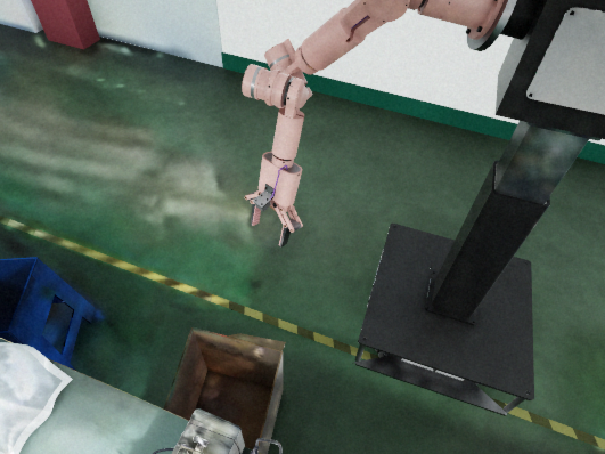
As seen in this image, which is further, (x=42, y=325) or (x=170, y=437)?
(x=42, y=325)

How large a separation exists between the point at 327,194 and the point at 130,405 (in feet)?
5.201

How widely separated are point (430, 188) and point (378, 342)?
1.215m

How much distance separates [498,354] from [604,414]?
23.79 inches

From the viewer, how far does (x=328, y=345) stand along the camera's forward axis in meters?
1.689

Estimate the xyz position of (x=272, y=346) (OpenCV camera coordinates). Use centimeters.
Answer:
(-9.4, 38.0, 131.9)

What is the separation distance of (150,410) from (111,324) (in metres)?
0.999

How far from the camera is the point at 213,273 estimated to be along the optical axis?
1901 mm

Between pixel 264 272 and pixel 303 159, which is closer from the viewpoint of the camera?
pixel 264 272

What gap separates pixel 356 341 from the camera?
5.592 ft

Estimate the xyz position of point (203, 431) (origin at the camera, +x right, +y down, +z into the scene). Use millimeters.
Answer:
(-169, 350, 710)

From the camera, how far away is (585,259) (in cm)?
202.4

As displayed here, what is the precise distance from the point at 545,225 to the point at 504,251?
1.250 metres

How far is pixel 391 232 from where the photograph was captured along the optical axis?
1.686 m

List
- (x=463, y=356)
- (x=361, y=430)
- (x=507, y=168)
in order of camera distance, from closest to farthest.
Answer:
(x=507, y=168) < (x=463, y=356) < (x=361, y=430)

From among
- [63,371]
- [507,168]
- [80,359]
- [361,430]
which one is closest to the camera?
[63,371]

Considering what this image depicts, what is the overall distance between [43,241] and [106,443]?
4.910 feet

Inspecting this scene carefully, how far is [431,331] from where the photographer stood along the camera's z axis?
140.2 centimetres

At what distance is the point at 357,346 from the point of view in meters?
1.692

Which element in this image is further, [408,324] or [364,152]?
[364,152]

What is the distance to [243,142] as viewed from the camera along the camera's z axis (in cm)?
252.7

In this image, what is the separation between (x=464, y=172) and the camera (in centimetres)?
241.6

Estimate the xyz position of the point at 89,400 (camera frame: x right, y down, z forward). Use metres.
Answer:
(-0.435, 0.356, 0.855)
